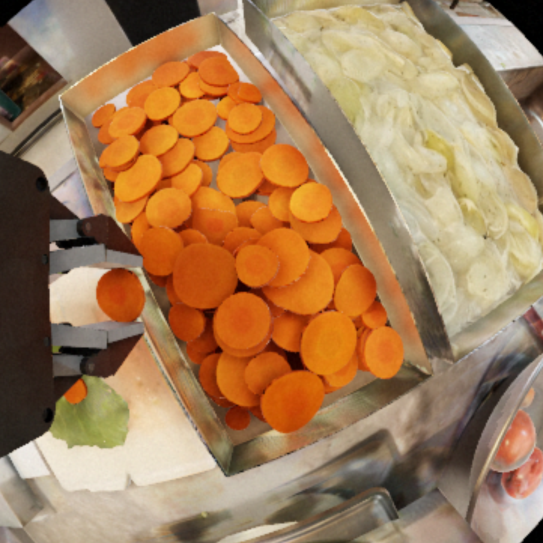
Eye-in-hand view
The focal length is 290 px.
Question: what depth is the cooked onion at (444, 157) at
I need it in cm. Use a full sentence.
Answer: The z-distance from the camera to the cooked onion at (444, 157) is 21.1 cm.

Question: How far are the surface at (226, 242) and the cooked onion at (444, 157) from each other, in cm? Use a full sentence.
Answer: The estimated distance from the cooked onion at (444, 157) to the surface at (226, 242) is 20.0 cm.

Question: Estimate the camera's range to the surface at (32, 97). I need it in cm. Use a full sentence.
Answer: Relative to the camera, the surface at (32, 97) sits at a depth of 92.2 cm.

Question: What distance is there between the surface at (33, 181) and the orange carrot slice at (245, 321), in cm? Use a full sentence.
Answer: As the crow flies, the surface at (33, 181) to the orange carrot slice at (245, 321) is 14.9 cm.

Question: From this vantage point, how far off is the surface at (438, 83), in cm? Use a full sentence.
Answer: The depth at the surface at (438, 83) is 21.6 cm.

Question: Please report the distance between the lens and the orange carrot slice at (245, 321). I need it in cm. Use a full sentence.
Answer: The orange carrot slice at (245, 321) is at a depth of 18.7 cm.

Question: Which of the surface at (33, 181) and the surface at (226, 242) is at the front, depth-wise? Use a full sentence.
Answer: Looking at the surface at (33, 181) and the surface at (226, 242), the camera sits closer to the surface at (33, 181).

